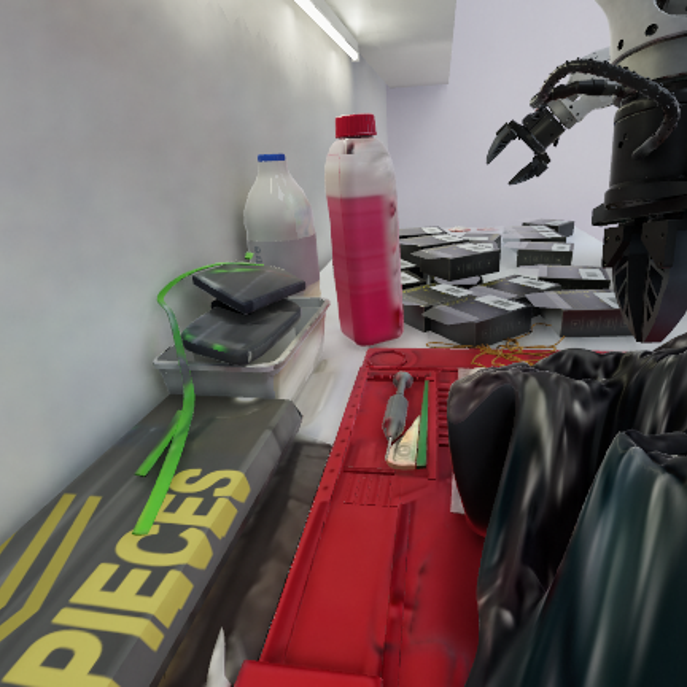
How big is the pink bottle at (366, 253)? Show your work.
Physical size ≈ 21.5 cm
Endpoints: (356, 136), (374, 344)
Apparent size = √((374 − 356)² + (344 − 136)²) = 209 px
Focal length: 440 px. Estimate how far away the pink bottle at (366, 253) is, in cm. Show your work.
Depth = focal length × physical size ÷ apparent size = 440 × 21.5 ÷ 209 = 45.3 cm
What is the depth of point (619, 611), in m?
0.128
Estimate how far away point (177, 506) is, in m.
0.243
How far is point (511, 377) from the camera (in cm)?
22.0
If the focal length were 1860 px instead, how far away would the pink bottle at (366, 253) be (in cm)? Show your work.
Depth = focal length × physical size ÷ apparent size = 1860 × 21.5 ÷ 209 = 191.3 cm
